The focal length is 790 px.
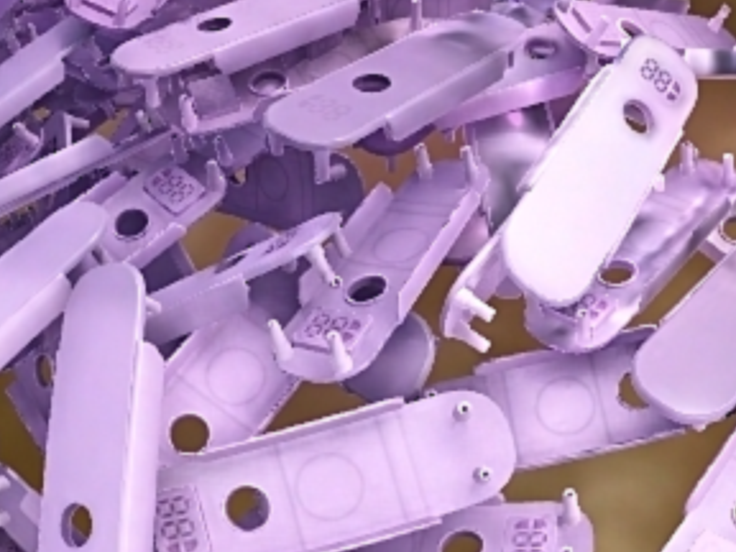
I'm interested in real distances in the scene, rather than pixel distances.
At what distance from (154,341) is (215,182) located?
54 millimetres

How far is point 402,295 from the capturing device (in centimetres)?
19.2

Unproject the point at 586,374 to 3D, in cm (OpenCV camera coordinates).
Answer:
(5.9, 2.8, 21.0)

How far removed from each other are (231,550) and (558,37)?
0.615ft

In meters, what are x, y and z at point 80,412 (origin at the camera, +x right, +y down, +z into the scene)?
(-0.066, 0.033, 0.174)

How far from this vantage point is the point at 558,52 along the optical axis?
246 mm

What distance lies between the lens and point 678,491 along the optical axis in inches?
7.64

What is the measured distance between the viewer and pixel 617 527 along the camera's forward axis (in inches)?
7.60

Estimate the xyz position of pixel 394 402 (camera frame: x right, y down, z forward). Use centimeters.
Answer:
(0.6, 2.9, 18.0)

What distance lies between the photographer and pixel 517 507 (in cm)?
19.7

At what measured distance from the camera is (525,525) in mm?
190

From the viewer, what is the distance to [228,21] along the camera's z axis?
8.78 inches

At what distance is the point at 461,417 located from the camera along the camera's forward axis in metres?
0.18

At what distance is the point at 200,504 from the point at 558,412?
9.5 cm

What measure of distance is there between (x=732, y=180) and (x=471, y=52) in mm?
94

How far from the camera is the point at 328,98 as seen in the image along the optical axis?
0.20 meters

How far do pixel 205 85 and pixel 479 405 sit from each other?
126mm
